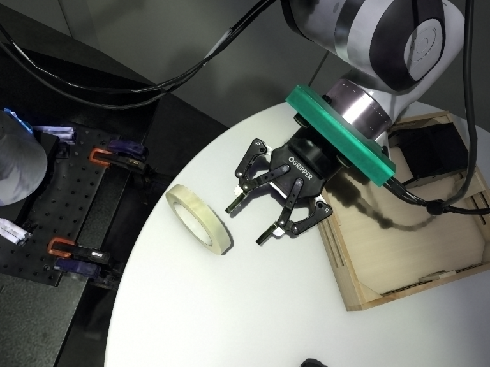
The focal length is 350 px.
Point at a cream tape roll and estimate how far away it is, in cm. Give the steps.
Pixel: (185, 202)
Opposite edges: (171, 188), (225, 249)
Apparent size = √((225 - 171)² + (249 - 188)²) = 81 px
Actual size ≈ 10.7 cm
Depth = focal length × actual size / apparent size = 350 × 10.7 / 81 = 46.2 cm
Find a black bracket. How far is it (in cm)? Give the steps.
Pixel: (435, 153)
Opposite edges: (421, 128), (439, 180)
Apparent size = √((439 - 421)² + (180 - 128)²) = 55 px
Actual size ≈ 9.6 cm
Depth = focal length × actual size / apparent size = 350 × 9.6 / 55 = 61.1 cm
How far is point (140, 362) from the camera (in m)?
0.46
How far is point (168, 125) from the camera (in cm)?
178.8
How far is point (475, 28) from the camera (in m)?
0.86
